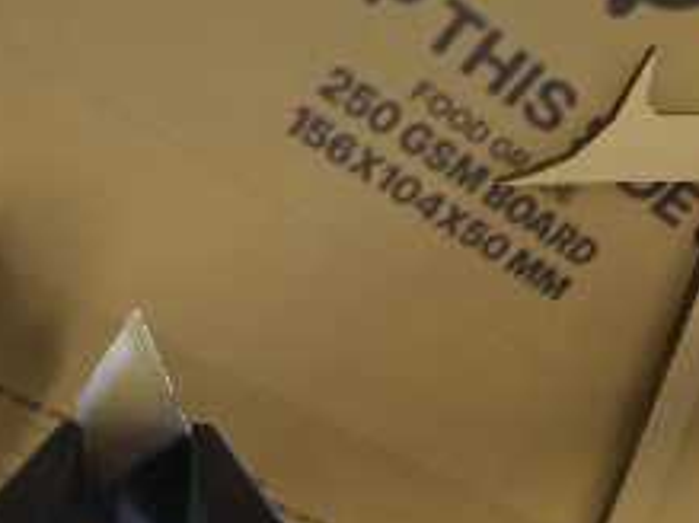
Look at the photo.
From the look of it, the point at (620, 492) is 221 mm from the camera.
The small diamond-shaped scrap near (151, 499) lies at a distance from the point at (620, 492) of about 146 mm.
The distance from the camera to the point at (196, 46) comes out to 141 mm.
